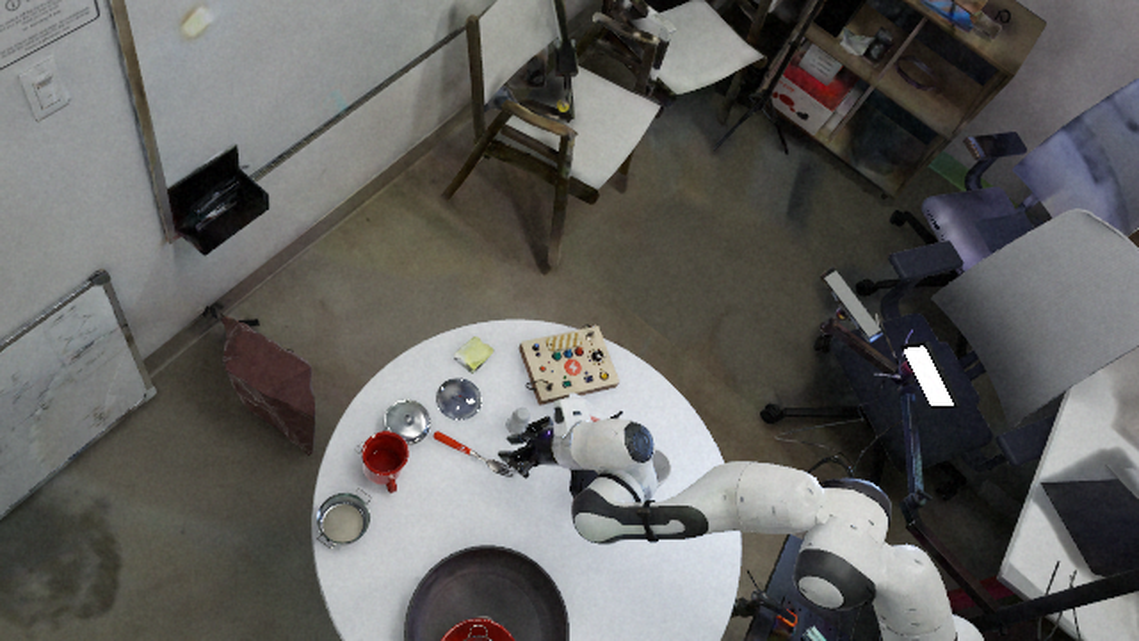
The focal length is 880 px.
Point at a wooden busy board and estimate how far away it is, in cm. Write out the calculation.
Location: (559, 365)
Endpoints: (528, 374), (608, 354)
Apparent size = √((608 − 528)² + (374 − 354)²) = 82 px
Real size ≈ 19.6 cm
Depth = focal length × real size ÷ apparent size = 880 × 19.6 ÷ 82 = 210.3 cm
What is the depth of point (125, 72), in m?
1.630
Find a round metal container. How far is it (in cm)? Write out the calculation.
Location: (340, 510)
Endpoints: (316, 520), (369, 520)
Apparent size = 369 − 316 = 53 px
Real size ≈ 10.1 cm
Depth = focal length × real size ÷ apparent size = 880 × 10.1 ÷ 53 = 167.7 cm
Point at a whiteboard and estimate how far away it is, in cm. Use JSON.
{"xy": [77, 385], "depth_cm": 214.9}
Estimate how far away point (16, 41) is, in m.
1.394
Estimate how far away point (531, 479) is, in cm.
186.5
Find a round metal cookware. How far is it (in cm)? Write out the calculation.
Location: (413, 424)
Endpoints: (389, 407), (427, 432)
Apparent size = √((427 − 389)² + (432 − 407)²) = 45 px
Real size ≈ 9.5 cm
Depth = focal length × real size ÷ apparent size = 880 × 9.5 ÷ 45 = 185.8 cm
